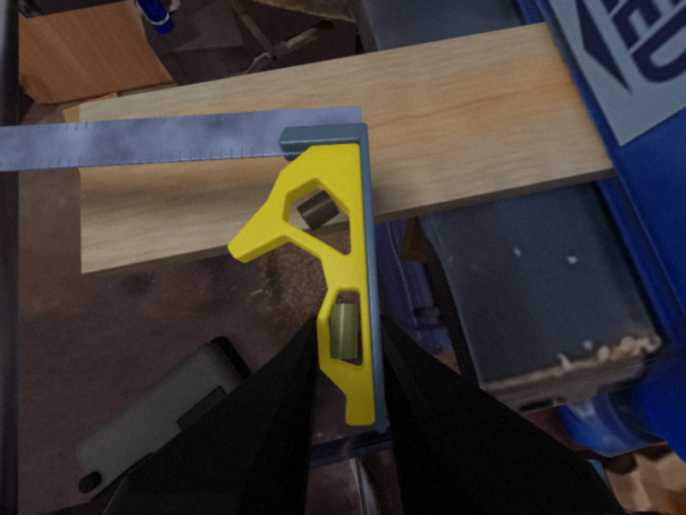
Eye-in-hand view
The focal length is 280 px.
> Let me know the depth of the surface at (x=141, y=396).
It's roughly 81.4 cm from the lens.
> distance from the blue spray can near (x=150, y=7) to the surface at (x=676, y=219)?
That's roughly 128.8 cm.
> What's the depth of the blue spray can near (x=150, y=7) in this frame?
85.3 cm.
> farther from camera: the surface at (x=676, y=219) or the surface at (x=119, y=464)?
I think the surface at (x=119, y=464).
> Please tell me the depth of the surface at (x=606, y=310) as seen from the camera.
Roughly 23.5 cm.
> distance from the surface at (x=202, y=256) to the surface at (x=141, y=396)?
Straight line: 85.0 cm.
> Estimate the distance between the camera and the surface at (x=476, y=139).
About 23.8 cm.
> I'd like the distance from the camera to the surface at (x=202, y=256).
23.5 cm.
